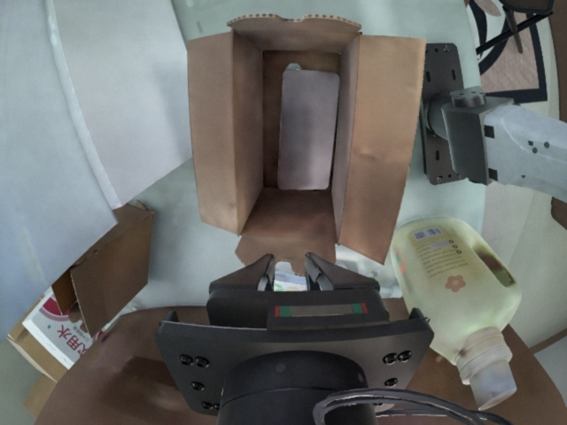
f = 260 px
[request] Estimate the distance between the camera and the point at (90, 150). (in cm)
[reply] 16.0 cm
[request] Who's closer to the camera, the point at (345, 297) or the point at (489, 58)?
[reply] the point at (345, 297)
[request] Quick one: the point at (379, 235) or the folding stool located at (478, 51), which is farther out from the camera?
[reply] the folding stool located at (478, 51)
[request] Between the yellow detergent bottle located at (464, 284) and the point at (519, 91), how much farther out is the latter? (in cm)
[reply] 38.5 cm
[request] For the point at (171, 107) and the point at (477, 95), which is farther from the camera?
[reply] the point at (171, 107)
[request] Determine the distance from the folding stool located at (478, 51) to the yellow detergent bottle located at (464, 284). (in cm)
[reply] 79.2 cm
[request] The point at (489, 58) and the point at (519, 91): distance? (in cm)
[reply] 19.5 cm
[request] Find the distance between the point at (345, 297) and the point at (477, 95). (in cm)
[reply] 22.2 cm
